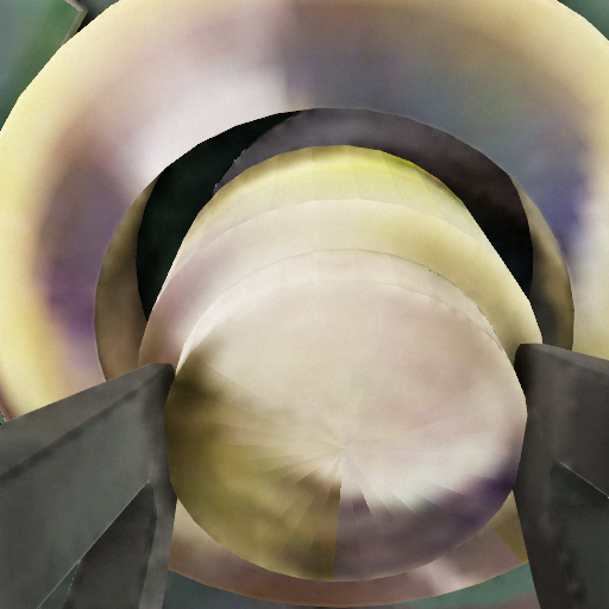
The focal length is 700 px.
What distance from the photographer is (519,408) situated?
74mm

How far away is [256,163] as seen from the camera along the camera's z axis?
10.4 centimetres

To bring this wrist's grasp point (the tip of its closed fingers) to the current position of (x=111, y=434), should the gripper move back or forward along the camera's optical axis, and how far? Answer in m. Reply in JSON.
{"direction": "back", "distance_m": 0.027}

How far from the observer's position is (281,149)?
0.103 metres

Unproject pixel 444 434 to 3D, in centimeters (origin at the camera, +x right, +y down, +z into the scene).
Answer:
(1.5, 1.4, 7.5)

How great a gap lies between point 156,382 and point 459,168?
58mm

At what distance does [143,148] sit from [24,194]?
0.054 feet

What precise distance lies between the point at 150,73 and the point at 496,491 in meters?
0.062

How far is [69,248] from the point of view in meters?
0.089

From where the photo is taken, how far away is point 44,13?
9.5 cm

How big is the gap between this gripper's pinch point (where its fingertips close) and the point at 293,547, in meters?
0.018

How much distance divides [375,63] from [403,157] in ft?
0.090

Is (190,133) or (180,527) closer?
(190,133)

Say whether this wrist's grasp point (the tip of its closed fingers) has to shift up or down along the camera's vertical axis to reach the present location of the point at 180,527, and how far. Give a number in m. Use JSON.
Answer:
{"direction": "down", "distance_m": 0.023}

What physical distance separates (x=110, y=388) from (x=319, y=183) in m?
0.034

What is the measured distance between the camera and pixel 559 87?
7.8 cm

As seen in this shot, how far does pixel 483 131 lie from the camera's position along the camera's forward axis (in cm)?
8.0

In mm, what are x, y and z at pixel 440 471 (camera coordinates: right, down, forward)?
(15, 19, 78)

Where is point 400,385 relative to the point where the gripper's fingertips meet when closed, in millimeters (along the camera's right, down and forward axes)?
(6, -3, -9)

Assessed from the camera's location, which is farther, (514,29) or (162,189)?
(162,189)

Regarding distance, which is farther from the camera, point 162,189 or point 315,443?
point 162,189

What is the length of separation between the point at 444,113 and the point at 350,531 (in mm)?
49

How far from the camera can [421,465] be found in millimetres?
77

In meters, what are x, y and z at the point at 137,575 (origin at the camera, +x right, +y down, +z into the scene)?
(-0.016, 0.026, 0.066)

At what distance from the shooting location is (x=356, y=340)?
0.231 feet
